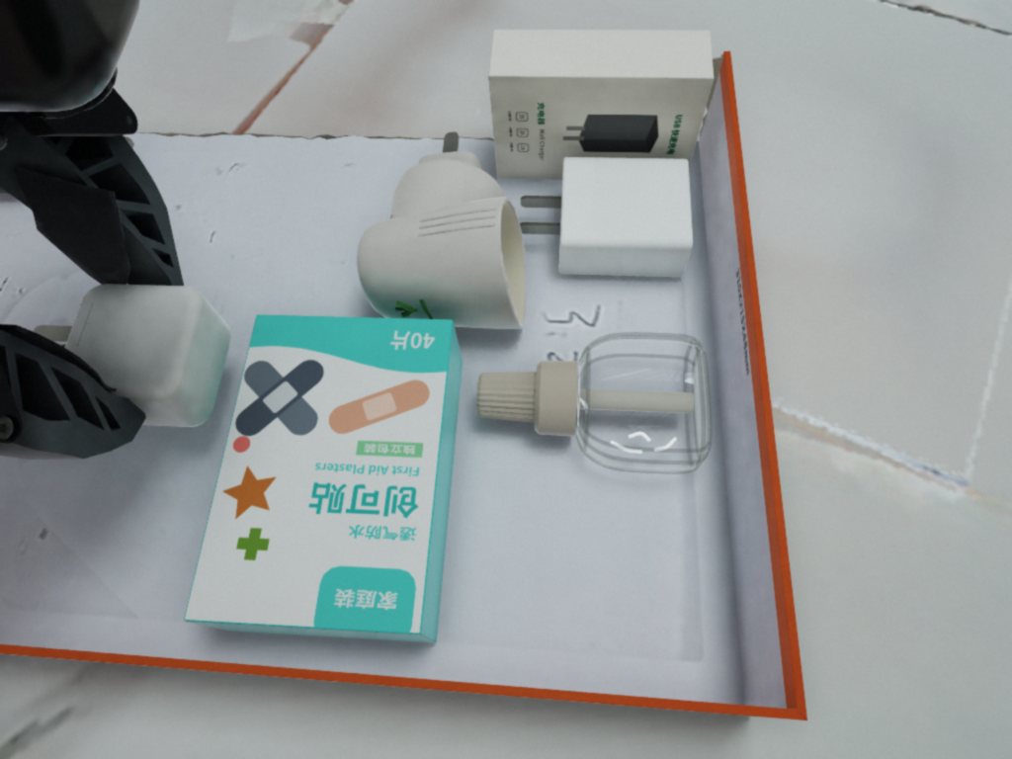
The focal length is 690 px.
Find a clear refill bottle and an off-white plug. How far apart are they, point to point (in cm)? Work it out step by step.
Clear refill bottle: at (644, 372), depth ≈ 22.1 cm
Off-white plug: at (455, 255), depth ≈ 22.0 cm
Offset across the image ≈ 7.1 cm
Depth offset = 22.1 - 22.0 = 0.1 cm
Distance = √(offset across the image² + depth offset²) = √(7.1² + 0.1²) = 7.1 cm
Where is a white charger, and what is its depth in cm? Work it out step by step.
Pixel: (611, 222)
Opposite edges: (605, 274), (607, 158)
Apparent span = √((607 - 605)² + (274 - 158)²) = 116 px
Actual span ≈ 4.4 cm
Distance from the camera = focal length · actual span / apparent span = 690 · 4.4 / 116 = 26.2 cm
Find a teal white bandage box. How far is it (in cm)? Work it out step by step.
Pixel: (334, 544)
Opposite edges: (309, 635), (339, 317)
Apparent span = √((339 - 309)² + (635 - 317)²) = 319 px
Actual span ≈ 9.9 cm
Distance from the camera = focal length · actual span / apparent span = 690 · 9.9 / 319 = 21.4 cm
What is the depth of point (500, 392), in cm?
22.6
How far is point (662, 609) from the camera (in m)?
0.216
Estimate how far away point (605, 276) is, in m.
0.268
